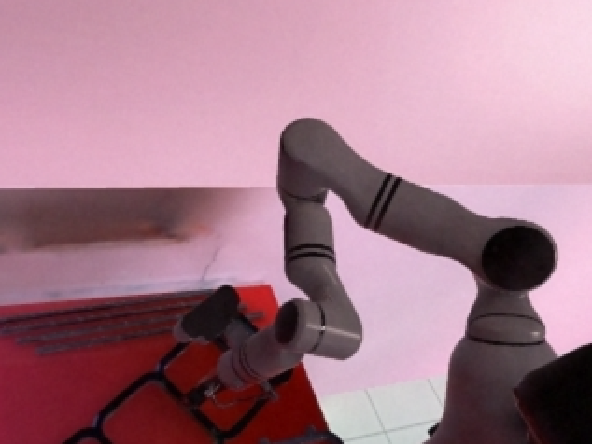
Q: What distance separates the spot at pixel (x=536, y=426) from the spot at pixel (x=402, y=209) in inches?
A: 10.3 inches.
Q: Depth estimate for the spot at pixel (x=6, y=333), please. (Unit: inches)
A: 31.6 inches.
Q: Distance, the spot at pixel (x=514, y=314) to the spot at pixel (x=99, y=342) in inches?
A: 25.3 inches.
